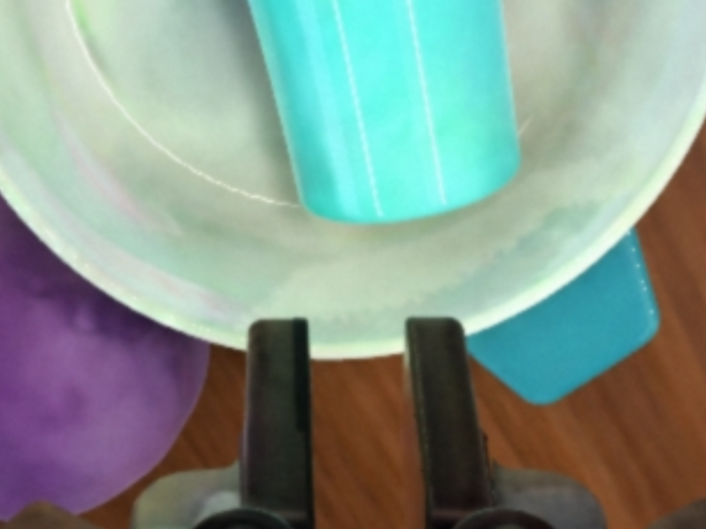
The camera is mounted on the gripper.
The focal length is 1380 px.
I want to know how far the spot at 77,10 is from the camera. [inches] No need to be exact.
The distance from the camera to the spot at 77,10 is 10 in.
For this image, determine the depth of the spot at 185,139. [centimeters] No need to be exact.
The distance from the camera to the spot at 185,139 is 27 cm.
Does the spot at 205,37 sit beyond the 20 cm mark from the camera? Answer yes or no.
Yes.
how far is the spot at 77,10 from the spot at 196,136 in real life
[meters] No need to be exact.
The straight-line distance between the spot at 196,136 and the spot at 77,10 is 0.03 m.
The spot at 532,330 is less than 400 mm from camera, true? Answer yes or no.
Yes.
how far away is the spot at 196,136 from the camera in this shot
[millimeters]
The range from the camera to the spot at 196,136 is 273 mm.
